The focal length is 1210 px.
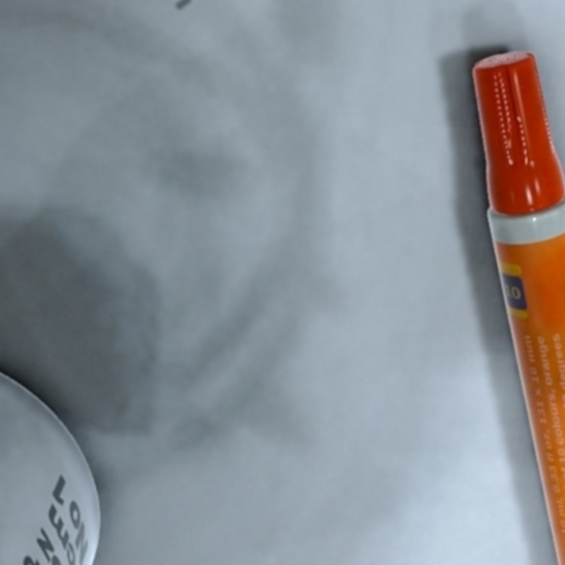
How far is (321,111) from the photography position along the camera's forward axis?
0.791 feet

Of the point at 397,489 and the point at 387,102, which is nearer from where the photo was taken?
the point at 387,102

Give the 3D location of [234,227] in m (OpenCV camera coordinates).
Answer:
(-0.010, -0.011, 0.252)

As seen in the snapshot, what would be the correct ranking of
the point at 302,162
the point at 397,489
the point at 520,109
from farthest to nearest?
the point at 397,489 > the point at 302,162 > the point at 520,109

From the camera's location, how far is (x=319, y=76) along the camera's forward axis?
23.8 centimetres

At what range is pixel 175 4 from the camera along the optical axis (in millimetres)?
237

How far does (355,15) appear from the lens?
9.18 inches

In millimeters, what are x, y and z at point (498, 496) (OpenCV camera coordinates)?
(48, 48, 268)

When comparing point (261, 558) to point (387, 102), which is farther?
point (261, 558)

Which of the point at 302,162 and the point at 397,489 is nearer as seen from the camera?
the point at 302,162

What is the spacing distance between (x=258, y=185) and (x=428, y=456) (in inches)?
2.81

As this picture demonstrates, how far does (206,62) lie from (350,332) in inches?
2.48

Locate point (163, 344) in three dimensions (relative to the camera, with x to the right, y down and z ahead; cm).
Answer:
(-2.6, 1.4, 26.5)

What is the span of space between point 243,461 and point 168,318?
0.124 feet

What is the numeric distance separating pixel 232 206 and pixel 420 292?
0.043m

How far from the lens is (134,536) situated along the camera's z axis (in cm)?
28.4

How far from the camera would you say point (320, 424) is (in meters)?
0.267

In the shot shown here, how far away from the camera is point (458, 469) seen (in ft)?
0.875

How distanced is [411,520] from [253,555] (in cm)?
3.9

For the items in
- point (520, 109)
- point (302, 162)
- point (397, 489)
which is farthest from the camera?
point (397, 489)

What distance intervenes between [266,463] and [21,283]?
0.218 ft

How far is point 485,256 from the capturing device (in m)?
0.247

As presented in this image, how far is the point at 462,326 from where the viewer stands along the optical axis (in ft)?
0.833
